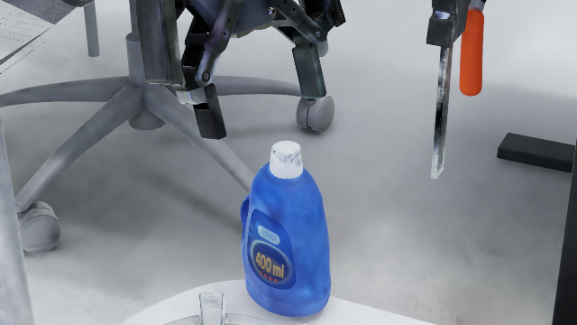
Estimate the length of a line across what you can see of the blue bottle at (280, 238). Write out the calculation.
True span ≈ 6.5 cm
Edge pixels: (241, 240), (328, 237)
Span in pixels = √((328 − 241)² + (240 − 237)²) = 87 px
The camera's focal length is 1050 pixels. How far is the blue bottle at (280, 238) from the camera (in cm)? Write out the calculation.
Distance = focal length × true span ÷ span in pixels = 1050 × 6.5 ÷ 87 = 78.4 cm
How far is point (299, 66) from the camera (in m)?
0.750
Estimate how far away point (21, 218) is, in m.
1.595
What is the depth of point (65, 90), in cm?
180.9
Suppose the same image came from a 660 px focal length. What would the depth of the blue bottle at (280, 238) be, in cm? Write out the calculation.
Distance = focal length × true span ÷ span in pixels = 660 × 6.5 ÷ 87 = 49.3 cm
